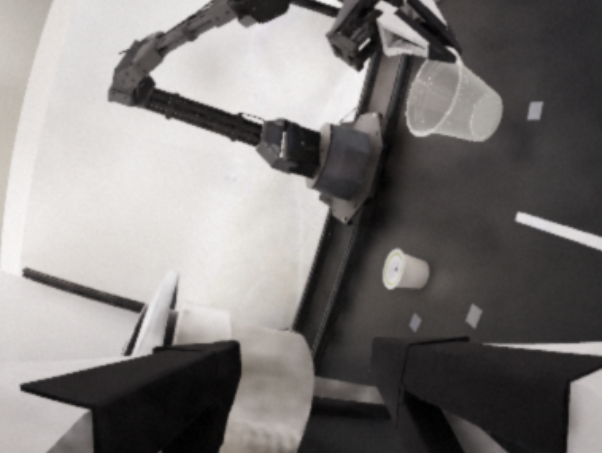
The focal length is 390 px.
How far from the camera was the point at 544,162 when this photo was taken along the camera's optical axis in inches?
12.51

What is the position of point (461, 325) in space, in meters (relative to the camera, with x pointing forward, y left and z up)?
(0.387, -0.171, -0.105)

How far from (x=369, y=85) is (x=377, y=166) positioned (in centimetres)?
28.3

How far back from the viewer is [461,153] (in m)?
0.456

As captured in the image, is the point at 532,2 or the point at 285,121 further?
the point at 285,121

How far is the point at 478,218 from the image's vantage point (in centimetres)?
40.1

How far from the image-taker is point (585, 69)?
10.71 inches

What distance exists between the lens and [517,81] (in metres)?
0.368

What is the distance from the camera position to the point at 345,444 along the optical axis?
0.956 ft

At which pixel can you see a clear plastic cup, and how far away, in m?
(439, 92), 0.394 m

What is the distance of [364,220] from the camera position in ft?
2.089

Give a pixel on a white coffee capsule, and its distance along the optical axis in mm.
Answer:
(401, 267), 459 mm

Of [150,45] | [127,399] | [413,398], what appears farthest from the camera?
[150,45]

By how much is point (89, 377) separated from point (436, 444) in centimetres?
6.4

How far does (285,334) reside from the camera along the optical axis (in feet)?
0.815

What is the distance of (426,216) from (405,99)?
9.66 inches

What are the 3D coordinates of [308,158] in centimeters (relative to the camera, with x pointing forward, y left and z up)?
(64.9, -1.4, 11.4)

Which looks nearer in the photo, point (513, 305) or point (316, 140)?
point (513, 305)

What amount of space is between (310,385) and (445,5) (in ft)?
1.987
